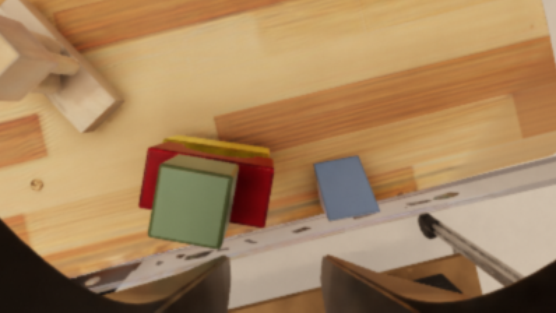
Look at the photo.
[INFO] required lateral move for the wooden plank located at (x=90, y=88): left
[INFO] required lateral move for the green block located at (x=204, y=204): left
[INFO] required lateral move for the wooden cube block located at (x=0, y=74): left
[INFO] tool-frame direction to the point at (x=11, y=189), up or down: down
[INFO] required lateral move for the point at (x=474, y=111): right
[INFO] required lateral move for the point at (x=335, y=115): right
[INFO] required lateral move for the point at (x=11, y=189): left
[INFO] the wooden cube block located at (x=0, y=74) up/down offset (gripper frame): up by 4.7 cm
